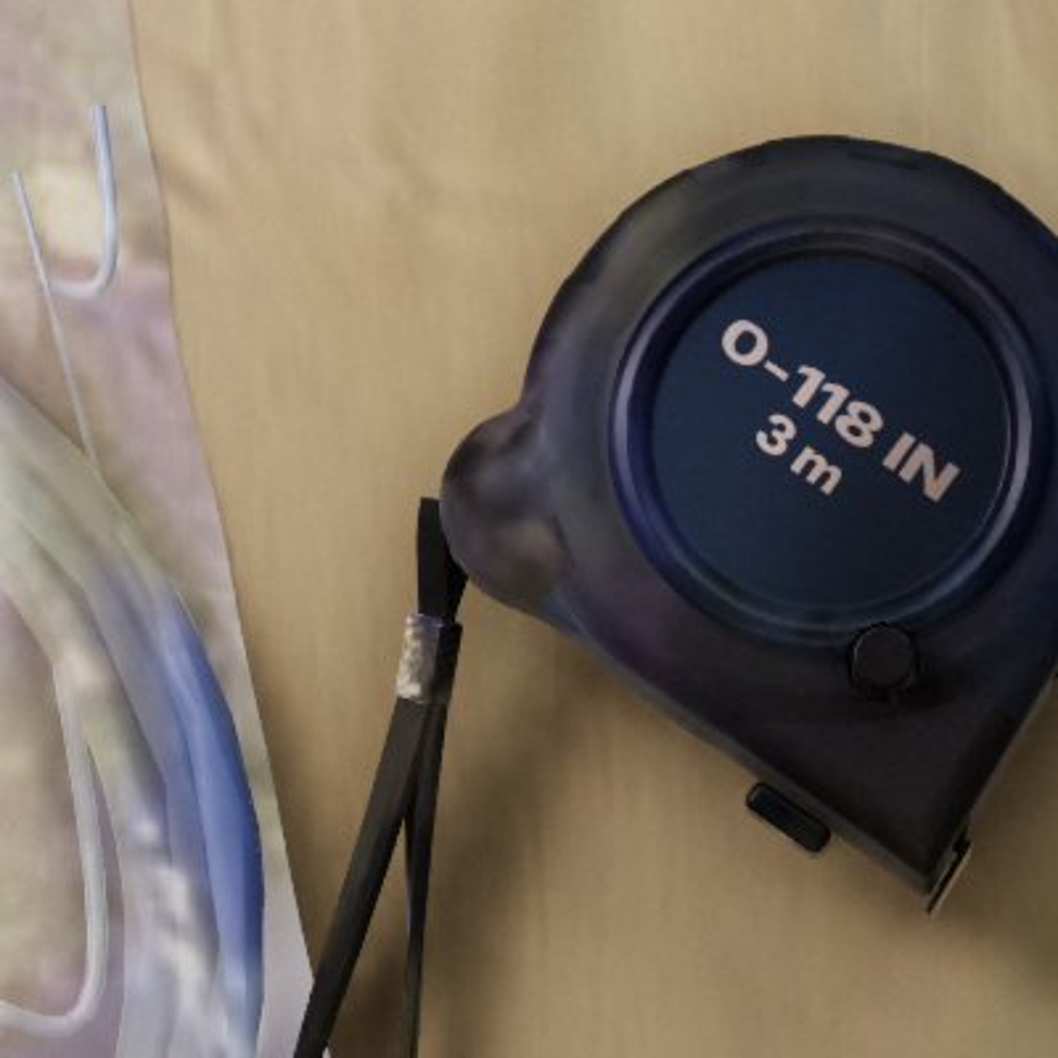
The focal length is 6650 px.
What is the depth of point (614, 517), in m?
0.636
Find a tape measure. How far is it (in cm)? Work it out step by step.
Position in the image: (802, 495)
Endpoints: (439, 496), (975, 816)
Apparent span = sqrt((975 - 439)^2 + (816 - 496)^2) = 624 px
Actual span: about 6.0 cm
Depth = focal length * actual span / apparent span = 6650 * 6.0 / 624 = 63.9 cm
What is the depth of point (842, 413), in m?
0.636
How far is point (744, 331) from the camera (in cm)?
63.8
